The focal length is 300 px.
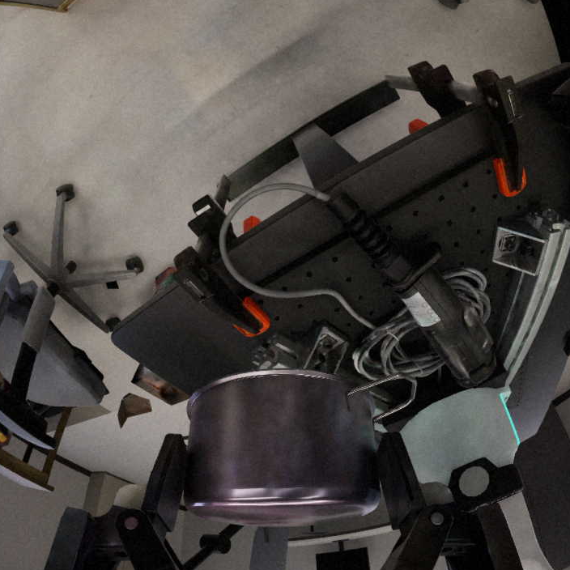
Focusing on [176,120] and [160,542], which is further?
[176,120]

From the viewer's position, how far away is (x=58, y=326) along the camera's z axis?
124.7 centimetres

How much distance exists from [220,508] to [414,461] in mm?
325

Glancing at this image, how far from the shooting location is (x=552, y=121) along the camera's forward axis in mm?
169

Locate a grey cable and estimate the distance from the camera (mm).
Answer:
(362, 355), 285 mm

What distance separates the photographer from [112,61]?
0.607 metres

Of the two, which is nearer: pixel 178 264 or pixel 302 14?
pixel 178 264

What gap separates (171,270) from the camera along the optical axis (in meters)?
1.039

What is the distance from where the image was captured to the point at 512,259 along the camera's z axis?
0.766 feet

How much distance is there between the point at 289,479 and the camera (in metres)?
0.082

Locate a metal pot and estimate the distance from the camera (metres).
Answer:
(308,461), 0.087 metres

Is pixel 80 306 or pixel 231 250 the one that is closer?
pixel 231 250

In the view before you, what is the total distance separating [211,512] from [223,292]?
17.6cm

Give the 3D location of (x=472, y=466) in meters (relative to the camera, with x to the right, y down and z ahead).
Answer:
(0.204, 0.195, 0.240)

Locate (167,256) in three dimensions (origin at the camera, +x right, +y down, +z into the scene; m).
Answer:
(-0.430, -0.106, 1.041)

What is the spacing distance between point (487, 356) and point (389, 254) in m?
0.166

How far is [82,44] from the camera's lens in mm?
549

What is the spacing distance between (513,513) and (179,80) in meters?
1.095

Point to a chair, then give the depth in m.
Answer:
[31, 349], 0.507 m

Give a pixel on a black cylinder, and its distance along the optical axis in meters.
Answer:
[431, 303], 0.225 meters

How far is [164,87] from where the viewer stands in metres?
0.686
